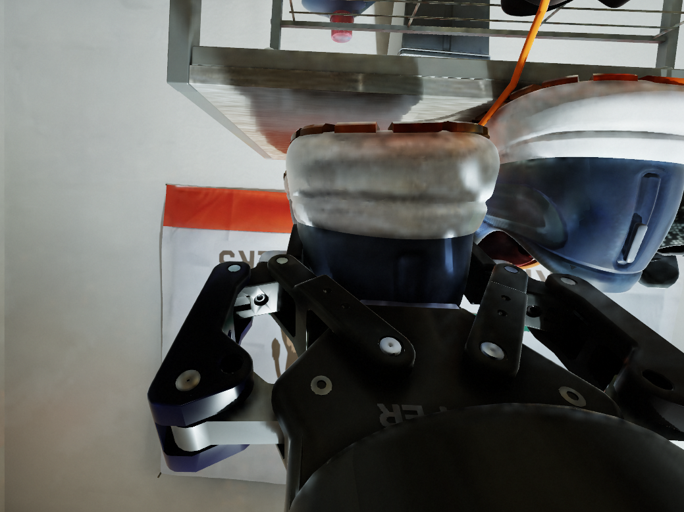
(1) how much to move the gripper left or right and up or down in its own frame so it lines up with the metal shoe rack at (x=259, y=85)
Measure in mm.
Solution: 71 millimeters left / 82 millimeters up
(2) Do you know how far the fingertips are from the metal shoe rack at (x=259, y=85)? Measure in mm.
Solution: 118 millimeters
